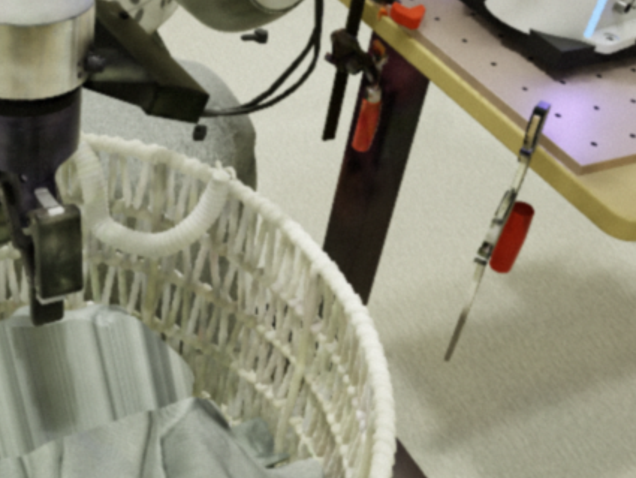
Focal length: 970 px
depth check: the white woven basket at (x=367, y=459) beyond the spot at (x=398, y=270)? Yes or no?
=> No.
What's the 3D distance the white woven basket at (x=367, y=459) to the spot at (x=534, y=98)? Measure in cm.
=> About 46.9 centimetres.
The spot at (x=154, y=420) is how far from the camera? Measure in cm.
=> About 67.2 centimetres.
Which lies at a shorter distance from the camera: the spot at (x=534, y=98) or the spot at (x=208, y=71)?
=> The spot at (x=534, y=98).
